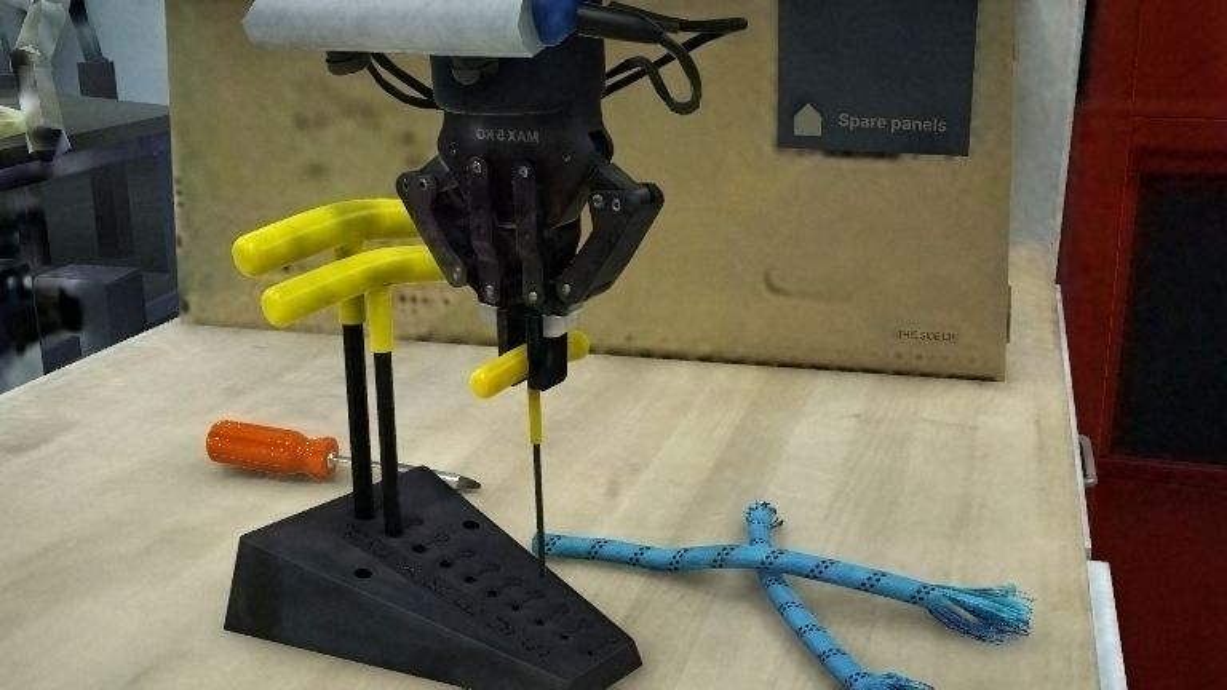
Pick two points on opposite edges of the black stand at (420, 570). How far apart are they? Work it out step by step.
True span ≈ 18.9 cm
Endpoints: (252, 530), (605, 615)
Apparent span = sqrt((605 - 252)^2 + (615 - 530)^2) = 363 px
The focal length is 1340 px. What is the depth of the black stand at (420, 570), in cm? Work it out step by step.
Distance = focal length * true span / apparent span = 1340 * 18.9 / 363 = 69.8 cm
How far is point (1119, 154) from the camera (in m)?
1.675
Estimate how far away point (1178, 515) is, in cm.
178.7
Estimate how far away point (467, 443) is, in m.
0.960
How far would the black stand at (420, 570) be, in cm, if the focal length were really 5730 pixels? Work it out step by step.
Distance = focal length * true span / apparent span = 5730 * 18.9 / 363 = 298.3 cm
